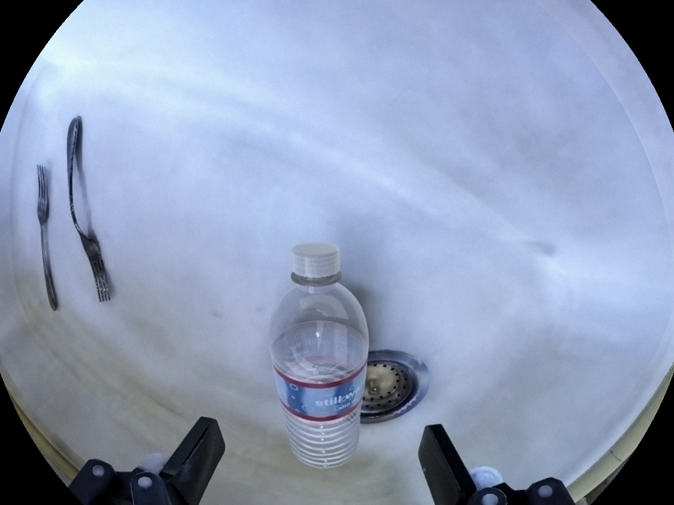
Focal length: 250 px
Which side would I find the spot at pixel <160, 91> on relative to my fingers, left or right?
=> left
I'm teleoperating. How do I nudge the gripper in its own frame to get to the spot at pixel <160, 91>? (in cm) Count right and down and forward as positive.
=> [-12.2, -19.3, 4.5]
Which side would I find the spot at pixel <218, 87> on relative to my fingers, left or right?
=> left
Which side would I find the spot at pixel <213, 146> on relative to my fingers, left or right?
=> left
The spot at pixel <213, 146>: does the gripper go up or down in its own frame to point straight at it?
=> up
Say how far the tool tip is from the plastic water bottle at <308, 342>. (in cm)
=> 4.4
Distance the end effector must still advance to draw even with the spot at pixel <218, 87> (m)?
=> 0.032
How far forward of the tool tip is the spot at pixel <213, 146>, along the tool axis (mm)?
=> 70
